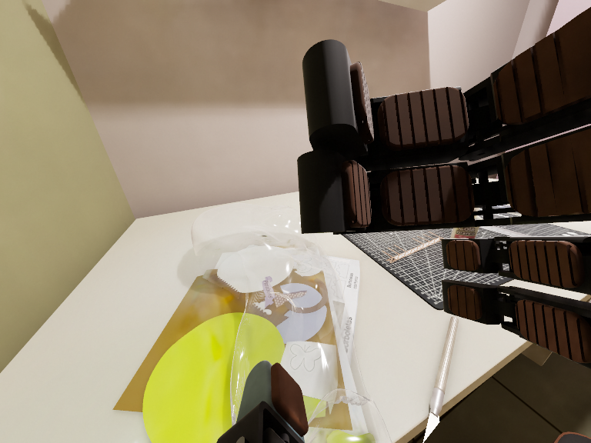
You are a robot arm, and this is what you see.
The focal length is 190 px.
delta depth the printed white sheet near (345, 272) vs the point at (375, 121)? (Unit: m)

It's 0.273 m farther away.

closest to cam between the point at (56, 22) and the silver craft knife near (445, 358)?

The silver craft knife near (445, 358) is in front.

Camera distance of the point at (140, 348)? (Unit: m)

Approximately 0.234 m.

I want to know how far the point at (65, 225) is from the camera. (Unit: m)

About 0.376 m.

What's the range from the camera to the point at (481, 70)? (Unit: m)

Looks like 1.127 m.

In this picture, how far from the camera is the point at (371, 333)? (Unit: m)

The depth is 0.234 m.

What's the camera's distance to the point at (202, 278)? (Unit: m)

I'd estimate 0.346 m.

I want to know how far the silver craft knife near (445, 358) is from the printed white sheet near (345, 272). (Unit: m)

Approximately 0.163 m.

